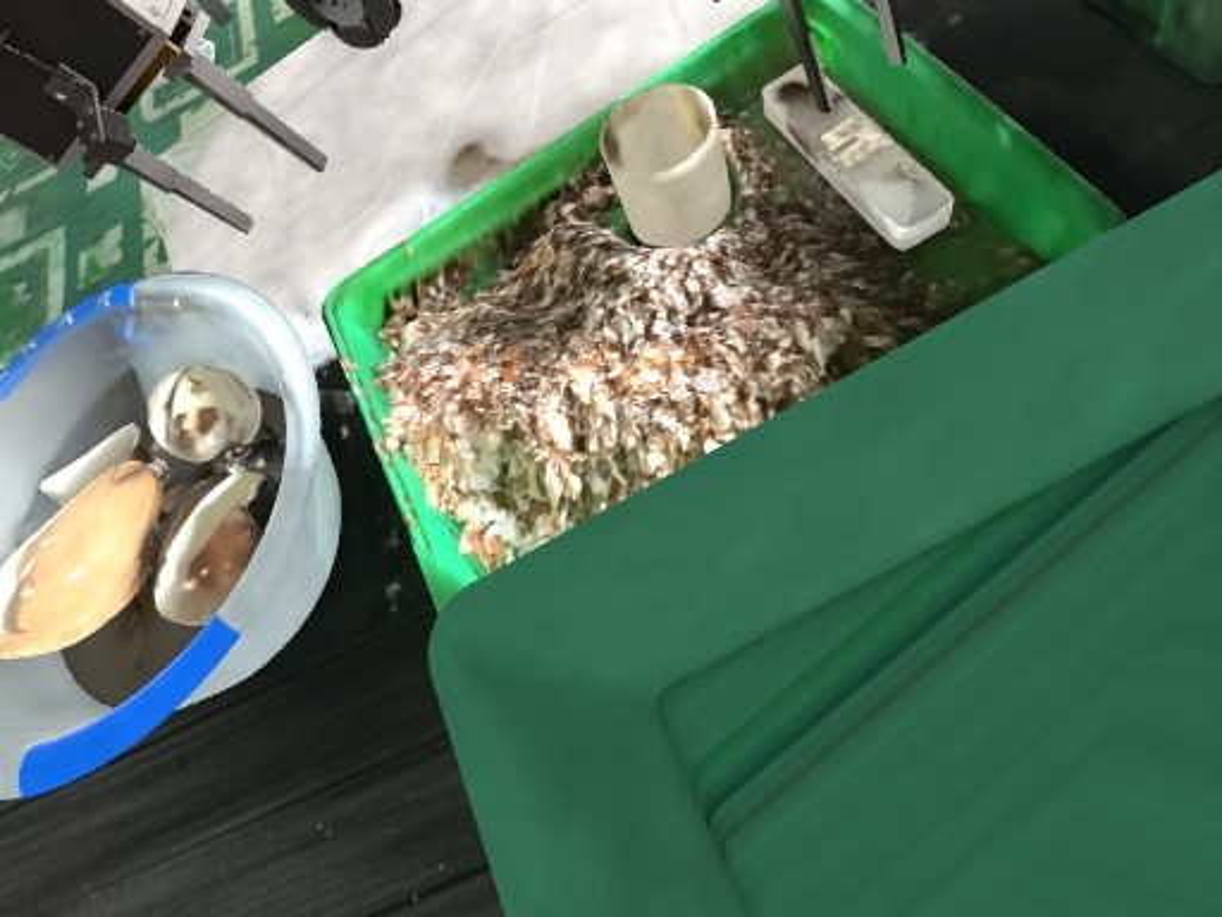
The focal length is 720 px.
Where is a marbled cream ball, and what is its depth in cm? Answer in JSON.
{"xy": [213, 399], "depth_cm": 59.5}
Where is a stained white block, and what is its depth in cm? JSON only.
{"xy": [924, 201], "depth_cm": 55.4}
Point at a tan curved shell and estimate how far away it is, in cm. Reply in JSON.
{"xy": [75, 574], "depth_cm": 58.4}
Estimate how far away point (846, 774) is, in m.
0.448
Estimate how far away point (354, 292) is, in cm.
66.0
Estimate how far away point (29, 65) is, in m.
0.409
